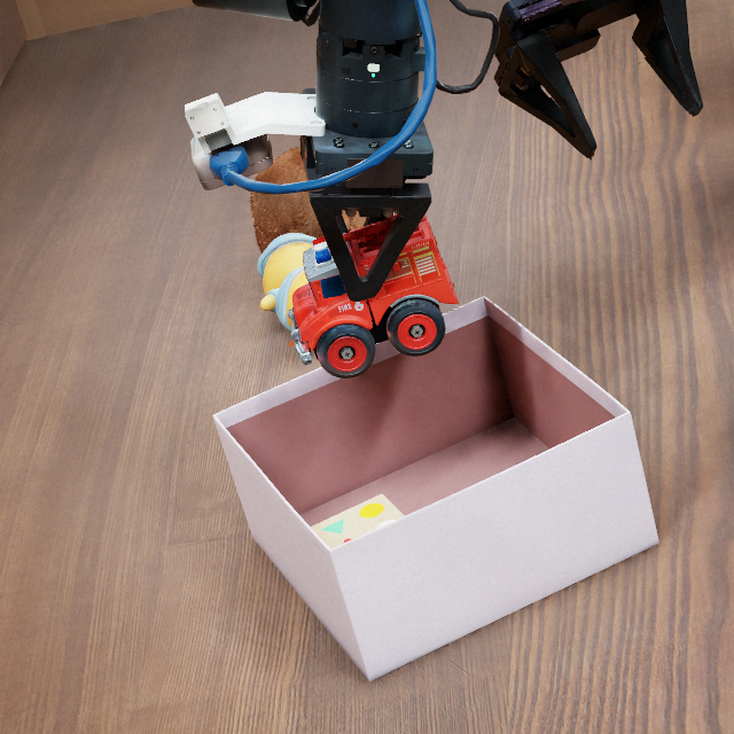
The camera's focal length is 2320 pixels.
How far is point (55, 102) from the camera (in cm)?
217.2
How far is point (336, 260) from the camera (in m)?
1.303
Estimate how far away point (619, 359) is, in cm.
152.3
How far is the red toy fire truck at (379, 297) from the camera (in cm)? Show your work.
True size ≈ 9.9 cm
Opposite edges: (289, 318), (451, 281)
Apparent size = √((451 - 289)² + (318 - 281)²) = 166 px
Distance = focal length × true size / apparent size = 2320 × 9.9 / 166 = 138.4 cm
